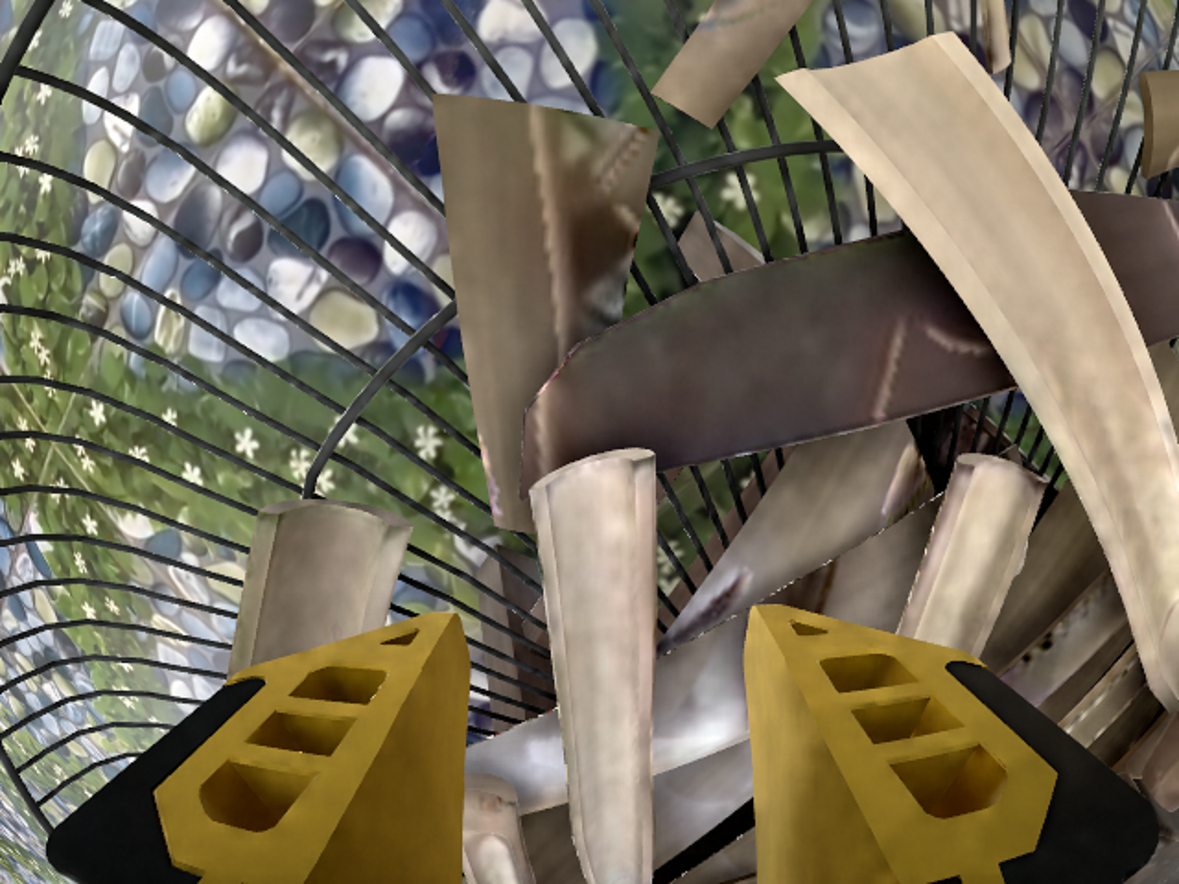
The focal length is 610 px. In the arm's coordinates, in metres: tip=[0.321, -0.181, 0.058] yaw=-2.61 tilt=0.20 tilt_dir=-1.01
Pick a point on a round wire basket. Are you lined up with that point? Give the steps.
Round wire basket: pixel (161, 43)
Going straight down, the gripper lands at: (606, 596)
Gap right in the picture ≈ -0.065 m
Gap up in the picture ≈ 0.100 m
Picture right, in the arm's axes = (cos(yaw), sin(yaw)) = (cos(-2.61), sin(-2.61)) = (-0.862, -0.507)
Picture up, in the arm's axes = (-sin(yaw), cos(yaw)) = (0.507, -0.862)
Move = gap right * picture right + gap up * picture up = -0.065 * (-0.862, -0.507) + 0.100 * (0.507, -0.862) = (0.107, -0.053) m
New position = tip + move = (0.321, -0.181) + (0.107, -0.053) = (0.428, -0.234) m
Distance to move = sqrt(0.107^2 + (-0.053)^2) = 0.119 m
Lined up (within 0.02 m)? 0.119 >= 0.02, so no
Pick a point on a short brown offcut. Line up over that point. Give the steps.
Short brown offcut: pixel (752, 35)
Going straight down, the gripper lands at: (606, 596)
Gap right in the picture ≈ 0.027 m
Gap up in the picture ≈ 0.095 m
Picture right, in the arm's axes = (cos(yaw), sin(yaw)) = (cos(-2.61), sin(-2.61)) = (-0.862, -0.507)
Picture up, in the arm's axes = (-sin(yaw), cos(yaw)) = (0.507, -0.862)
Move = gap right * picture right + gap up * picture up = 0.027 * (-0.862, -0.507) + 0.095 * (0.507, -0.862) = (0.025, -0.096) m
New position = tip + move = (0.321, -0.181) + (0.025, -0.096) = (0.346, -0.277) m
Distance to move = sqrt(0.025^2 + (-0.096)^2) = 0.099 m
Lined up before moving (within 0.02 m)? 0.099 >= 0.02, so no
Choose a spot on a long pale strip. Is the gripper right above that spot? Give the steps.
Long pale strip: pixel (1012, 256)
Going straight down, the gripper lands at: (606, 596)
Gap right in the picture ≈ 0.069 m
Gap up in the picture ≈ 0.059 m
Picture right, in the arm's axes = (cos(yaw), sin(yaw)) = (cos(-2.61), sin(-2.61)) = (-0.862, -0.507)
Picture up, in the arm's axes = (-sin(yaw), cos(yaw)) = (0.507, -0.862)
Move = gap right * picture right + gap up * picture up = 0.069 * (-0.862, -0.507) + 0.059 * (0.507, -0.862) = (-0.030, -0.086) m
New position = tip + move = (0.321, -0.181) + (-0.030, -0.086) = (0.291, -0.267) m
Distance to move = sqrt((-0.030)^2 + (-0.086)^2) = 0.091 m
Lined up (within 0.02 m)? 0.091 >= 0.02, so no
